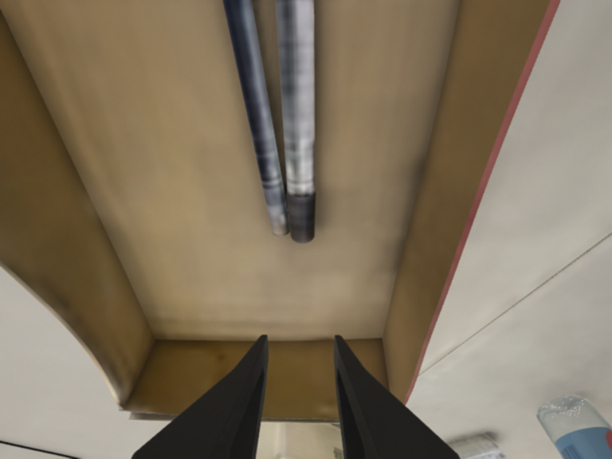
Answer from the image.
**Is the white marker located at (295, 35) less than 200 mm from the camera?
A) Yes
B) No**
A

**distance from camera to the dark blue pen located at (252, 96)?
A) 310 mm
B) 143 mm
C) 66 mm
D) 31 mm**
B

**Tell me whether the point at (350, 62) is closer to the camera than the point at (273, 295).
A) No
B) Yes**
B

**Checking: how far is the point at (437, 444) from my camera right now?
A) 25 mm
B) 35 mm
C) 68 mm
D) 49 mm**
C

